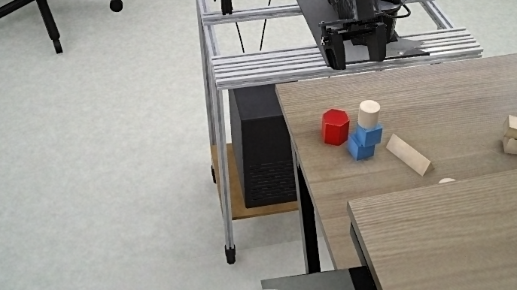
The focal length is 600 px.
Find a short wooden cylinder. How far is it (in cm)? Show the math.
Location: (366, 121)
Endpoints: (367, 129), (370, 99)
Size in the image = sqrt((370 - 367)^2 + (129 - 99)^2) = 30 px
Real size ≈ 4.2 cm
Distance from the camera = focal length * real size / size in the image = 600 * 4.2 / 30 = 84.0 cm
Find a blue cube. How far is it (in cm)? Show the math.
Location: (360, 153)
Endpoints: (347, 141), (371, 156)
Size in the image = sqrt((371 - 347)^2 + (156 - 141)^2) = 28 px
Real size ≈ 4.2 cm
Distance from the camera = focal length * real size / size in the image = 600 * 4.2 / 28 = 90.0 cm
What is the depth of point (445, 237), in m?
0.616
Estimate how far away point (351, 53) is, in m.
1.106
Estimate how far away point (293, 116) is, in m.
0.974
